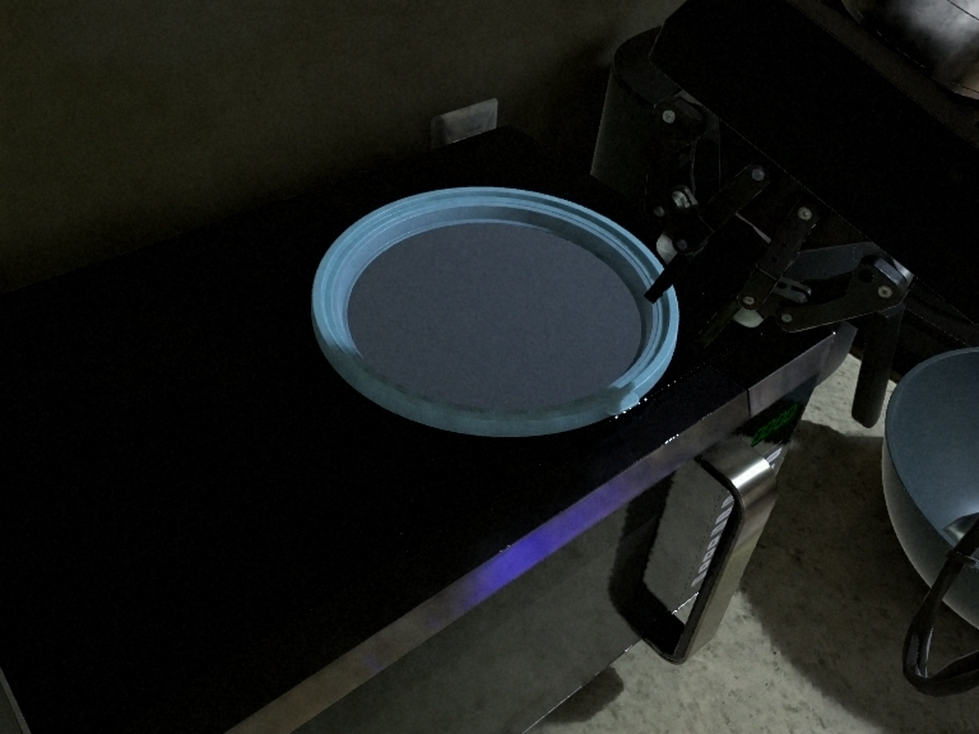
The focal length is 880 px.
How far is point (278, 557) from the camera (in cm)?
40.8
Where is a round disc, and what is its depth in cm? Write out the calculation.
Location: (388, 315)
Opposite edges: (311, 312), (677, 312)
Size in pixels = 677 - 311 = 366 px
True size ~ 21.9 cm
Depth = focal length * true size / size in pixels = 880 * 21.9 / 366 = 52.7 cm
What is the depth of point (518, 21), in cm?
75.2
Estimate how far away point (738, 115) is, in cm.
27.4
